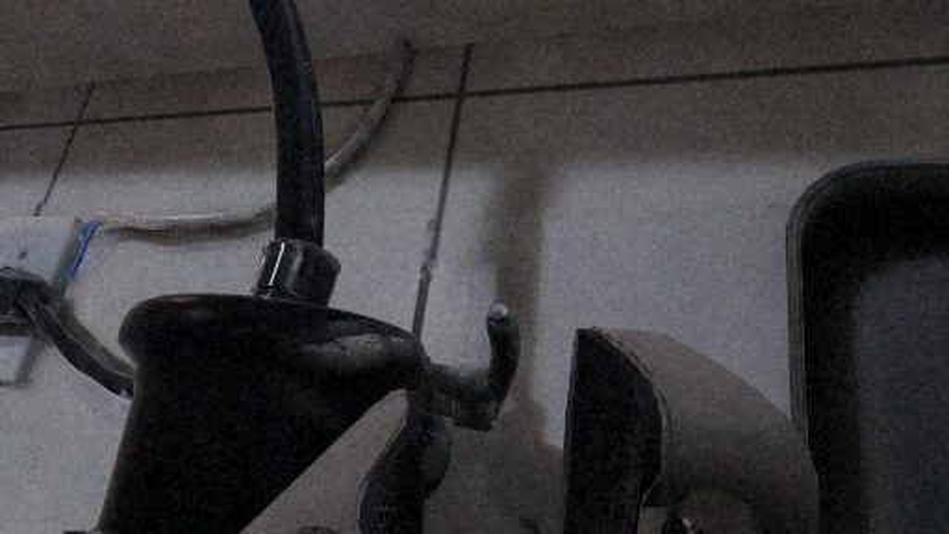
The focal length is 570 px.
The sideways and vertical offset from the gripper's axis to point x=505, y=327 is 0.2 inches right and 0.4 inches down.
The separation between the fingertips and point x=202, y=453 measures 3.2 inches.
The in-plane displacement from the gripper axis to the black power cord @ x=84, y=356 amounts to 8.6 inches left and 3.7 inches down.
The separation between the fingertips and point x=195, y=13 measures 13.8 inches.
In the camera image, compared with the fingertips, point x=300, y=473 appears lower.
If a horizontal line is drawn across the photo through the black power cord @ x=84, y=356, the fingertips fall below it.
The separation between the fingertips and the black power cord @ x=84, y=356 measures 11.8 inches.
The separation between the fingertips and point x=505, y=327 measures 2.2 inches.
